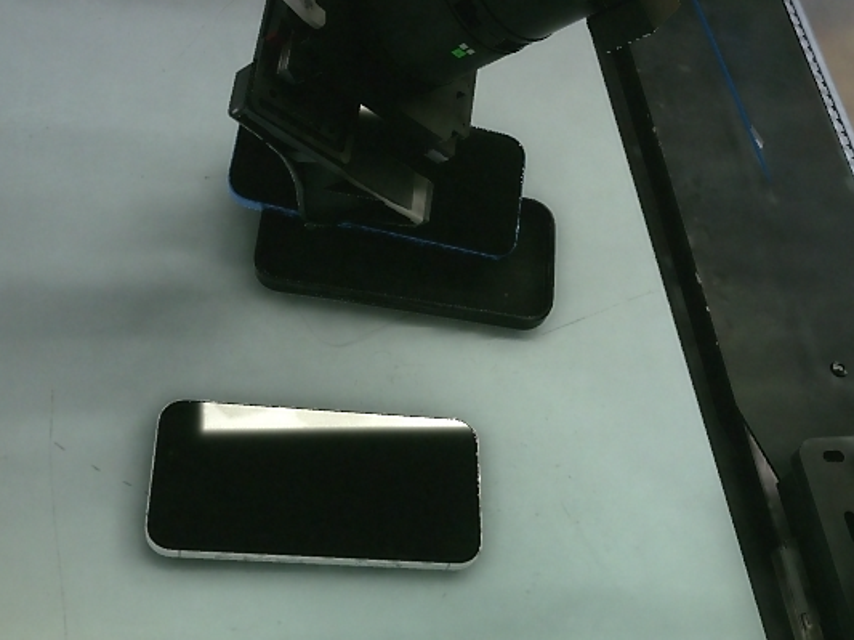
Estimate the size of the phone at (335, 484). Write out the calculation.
True size ≈ 14.6 cm
Endpoints: (150, 476), (480, 492)
Apparent size = √((480 − 150)² + (492 − 476)²) = 330 px
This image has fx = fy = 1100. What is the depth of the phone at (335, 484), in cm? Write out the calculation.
Depth = focal length × true size / apparent size = 1100 × 14.6 / 330 = 48.7 cm
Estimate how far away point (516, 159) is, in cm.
57.2
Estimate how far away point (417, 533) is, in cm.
48.7
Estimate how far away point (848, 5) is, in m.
0.737
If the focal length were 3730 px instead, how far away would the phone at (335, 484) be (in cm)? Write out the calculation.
Depth = focal length × true size / apparent size = 3730 × 14.6 / 330 = 165.0 cm
